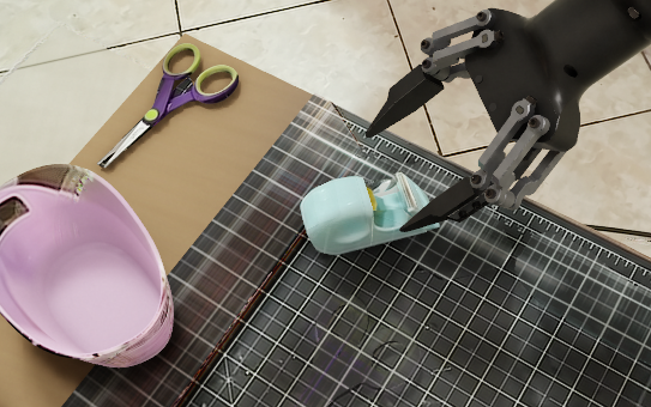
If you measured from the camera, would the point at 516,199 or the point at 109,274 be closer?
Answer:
the point at 516,199
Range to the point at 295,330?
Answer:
53.4 centimetres
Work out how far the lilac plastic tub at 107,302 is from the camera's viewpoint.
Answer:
55.1 centimetres
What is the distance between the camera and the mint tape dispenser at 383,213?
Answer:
53.1 centimetres
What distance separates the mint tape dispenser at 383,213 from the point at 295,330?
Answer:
9.8 centimetres
